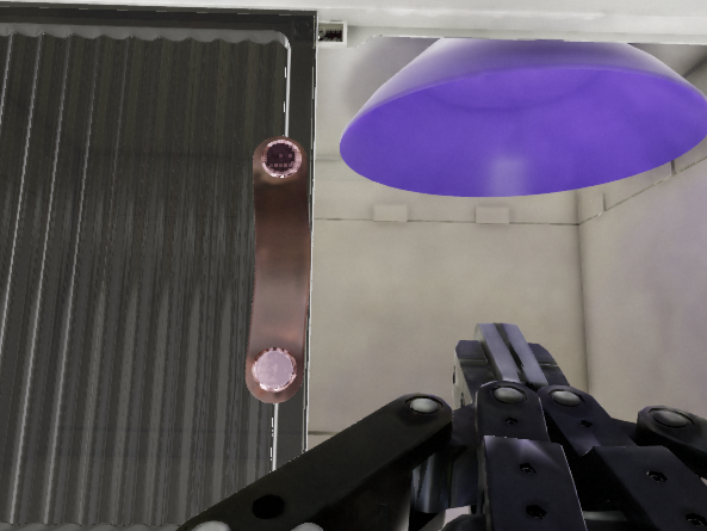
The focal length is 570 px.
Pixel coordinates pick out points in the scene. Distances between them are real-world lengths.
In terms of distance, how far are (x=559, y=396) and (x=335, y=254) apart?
0.388 metres

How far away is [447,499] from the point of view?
0.112 meters

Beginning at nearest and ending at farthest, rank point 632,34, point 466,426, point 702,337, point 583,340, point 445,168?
1. point 466,426
2. point 632,34
3. point 702,337
4. point 445,168
5. point 583,340

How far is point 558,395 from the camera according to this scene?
0.118 m

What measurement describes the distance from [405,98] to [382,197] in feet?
0.513

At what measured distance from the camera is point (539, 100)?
1.243 ft

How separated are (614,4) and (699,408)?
0.240 meters

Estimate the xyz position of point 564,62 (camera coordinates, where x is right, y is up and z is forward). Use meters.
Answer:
(0.087, 0.084, 0.235)

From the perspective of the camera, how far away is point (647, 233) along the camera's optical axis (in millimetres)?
396

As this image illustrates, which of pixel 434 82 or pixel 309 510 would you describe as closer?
pixel 309 510

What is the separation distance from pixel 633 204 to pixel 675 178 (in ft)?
0.173

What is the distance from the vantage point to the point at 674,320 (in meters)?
0.366

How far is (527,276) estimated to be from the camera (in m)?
0.501

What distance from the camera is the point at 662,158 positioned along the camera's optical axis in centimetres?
34.9

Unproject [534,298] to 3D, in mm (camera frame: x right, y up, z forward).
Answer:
(156, -28, 498)

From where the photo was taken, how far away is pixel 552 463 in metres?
0.089
